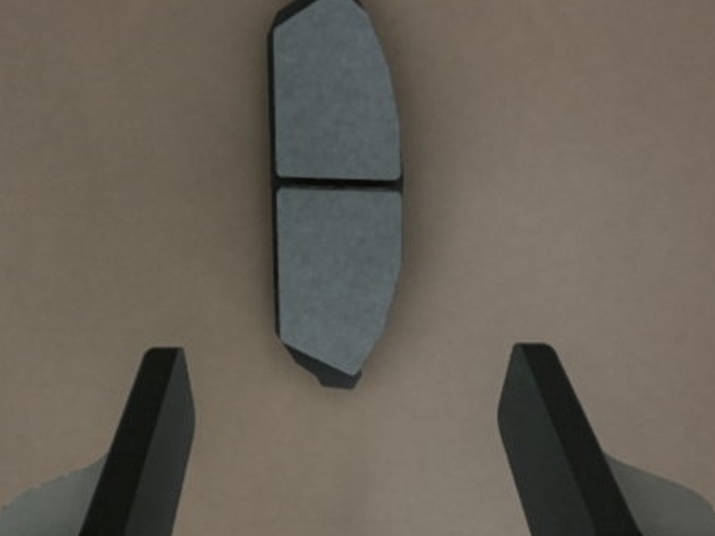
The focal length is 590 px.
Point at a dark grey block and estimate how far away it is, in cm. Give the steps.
Location: (330, 213)
Opposite edges: (270, 180), (402, 176)
Span in pixels = sqrt((402 - 270)^2 + (180 - 176)^2) = 132 px
Actual span ≈ 3.8 cm
Depth = focal length * actual span / span in pixels = 590 * 3.8 / 132 = 17.0 cm
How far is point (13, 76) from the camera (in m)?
0.168
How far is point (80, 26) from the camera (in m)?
0.164
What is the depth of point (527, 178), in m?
0.170
